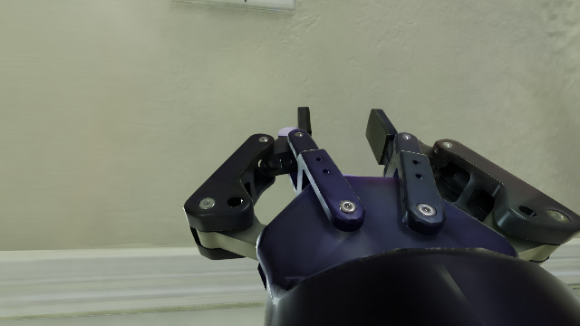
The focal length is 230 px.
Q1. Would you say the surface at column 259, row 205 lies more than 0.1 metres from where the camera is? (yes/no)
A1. yes

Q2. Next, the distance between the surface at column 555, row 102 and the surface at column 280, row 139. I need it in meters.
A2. A string stretched from the surface at column 555, row 102 to the surface at column 280, row 139 would measure 0.390 metres.

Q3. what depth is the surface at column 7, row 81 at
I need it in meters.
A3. The surface at column 7, row 81 lies at roughly 0.222 metres from the camera.

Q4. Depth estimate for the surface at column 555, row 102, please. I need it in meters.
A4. Judging by eye, the surface at column 555, row 102 is 0.300 metres from the camera.

